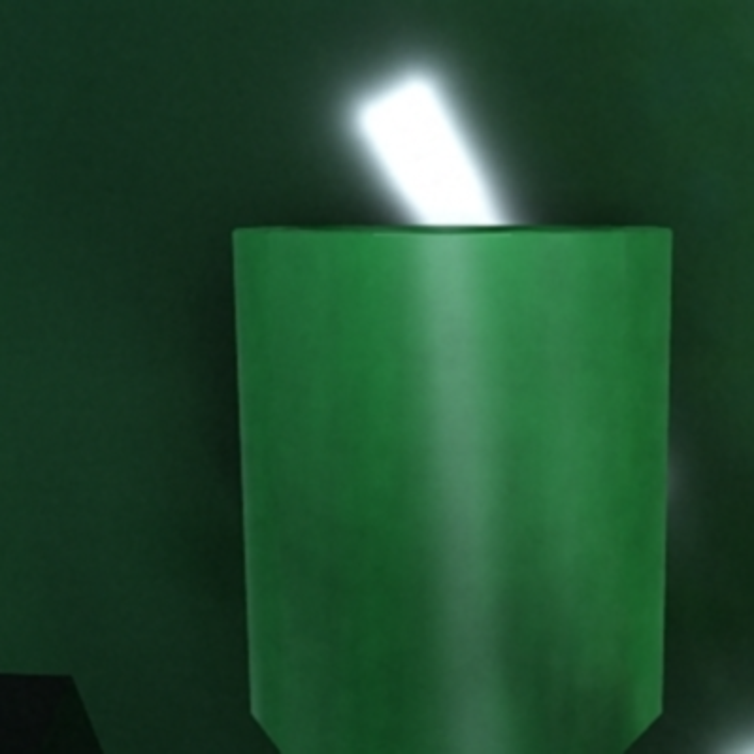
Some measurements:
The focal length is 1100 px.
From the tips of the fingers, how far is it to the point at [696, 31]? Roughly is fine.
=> Approximately 0.09 metres.
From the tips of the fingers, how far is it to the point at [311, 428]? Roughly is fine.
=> Approximately 0.03 metres.
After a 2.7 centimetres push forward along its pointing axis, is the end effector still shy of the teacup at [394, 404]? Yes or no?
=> No.
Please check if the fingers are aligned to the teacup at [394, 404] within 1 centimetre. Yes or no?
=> No.
